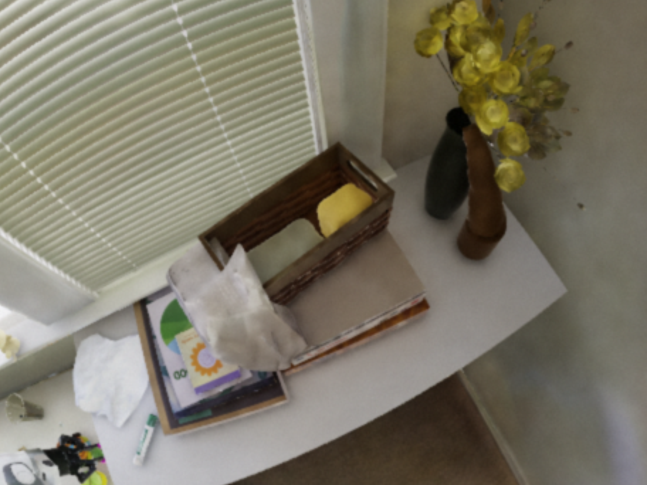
how about the spot at (x=589, y=407), is it farther than 160 centimeters from the camera
(Y/N)
N
what is distance of the white cloth at pixel (x=260, y=341) to the camera
Approx. 52.8 centimeters
Work out whether the spot at (x=185, y=264) or the spot at (x=502, y=85) is the more distant one.
The spot at (x=185, y=264)
For this image, determine the depth of the spot at (x=331, y=343).
Approx. 63.4 centimeters
Which sits in front relative to the camera, the spot at (x=342, y=12) or the spot at (x=483, y=166)?
The spot at (x=342, y=12)
I want to know how far the spot at (x=630, y=243) is from the camera.
Approx. 49.7 centimeters
So how far is the white cloth at pixel (x=260, y=341) from the spot at (x=342, y=12)?
Approx. 47.7 centimeters
Distance, the spot at (x=630, y=243) to the spot at (x=483, y=166)?
Approx. 30.5 centimeters
